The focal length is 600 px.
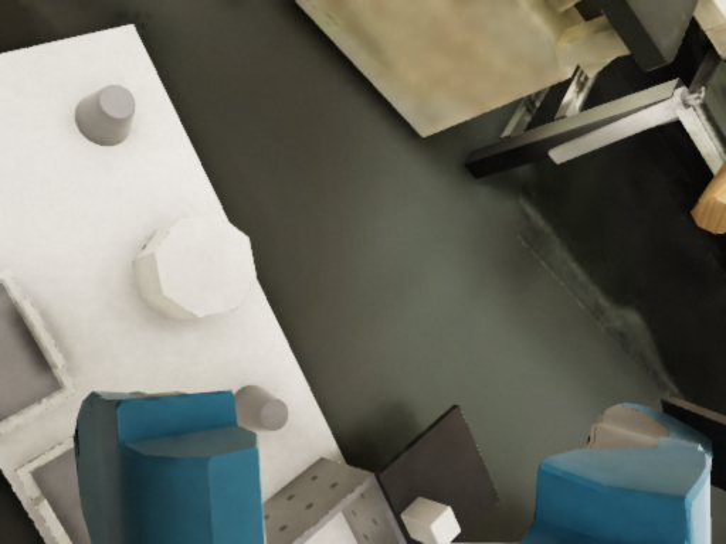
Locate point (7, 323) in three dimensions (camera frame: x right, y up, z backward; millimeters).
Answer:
(-141, -21, -240)

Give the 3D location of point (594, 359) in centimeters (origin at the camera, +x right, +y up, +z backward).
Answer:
(18.3, -6.9, -47.7)

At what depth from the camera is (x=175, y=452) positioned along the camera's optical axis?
0.294 ft

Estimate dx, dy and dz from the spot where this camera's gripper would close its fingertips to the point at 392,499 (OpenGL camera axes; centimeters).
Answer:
(0.1, -5.6, -10.0)

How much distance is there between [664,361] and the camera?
530 mm

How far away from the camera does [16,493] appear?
237 mm

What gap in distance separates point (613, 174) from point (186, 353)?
1.296ft

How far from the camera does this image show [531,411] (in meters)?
0.43

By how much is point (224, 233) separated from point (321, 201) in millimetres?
93

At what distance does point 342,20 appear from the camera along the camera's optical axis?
1.099 feet

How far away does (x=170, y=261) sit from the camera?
0.24 metres

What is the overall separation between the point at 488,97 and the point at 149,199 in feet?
0.61

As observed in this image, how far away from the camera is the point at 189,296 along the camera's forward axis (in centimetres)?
24.6

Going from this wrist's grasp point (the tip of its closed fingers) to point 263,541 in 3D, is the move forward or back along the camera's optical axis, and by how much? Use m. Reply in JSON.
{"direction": "back", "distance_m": 0.085}

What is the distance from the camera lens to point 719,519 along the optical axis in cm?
55.7

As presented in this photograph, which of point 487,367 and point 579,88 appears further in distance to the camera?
point 487,367

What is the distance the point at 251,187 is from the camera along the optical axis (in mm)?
316

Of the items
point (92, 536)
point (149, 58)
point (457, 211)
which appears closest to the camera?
point (92, 536)

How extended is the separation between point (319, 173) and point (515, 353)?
19.2 cm

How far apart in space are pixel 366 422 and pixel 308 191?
0.14m

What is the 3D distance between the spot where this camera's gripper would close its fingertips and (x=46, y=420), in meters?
0.16

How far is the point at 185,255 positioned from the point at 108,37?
110 millimetres

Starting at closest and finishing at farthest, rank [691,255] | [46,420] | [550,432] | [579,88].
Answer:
[46,420] → [579,88] → [550,432] → [691,255]

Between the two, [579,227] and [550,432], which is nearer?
[550,432]

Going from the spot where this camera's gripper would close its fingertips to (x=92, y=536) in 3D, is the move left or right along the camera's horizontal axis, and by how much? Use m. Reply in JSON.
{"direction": "left", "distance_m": 0.067}

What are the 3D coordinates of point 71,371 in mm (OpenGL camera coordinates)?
(-121, -42, -252)

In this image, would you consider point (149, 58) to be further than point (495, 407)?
No
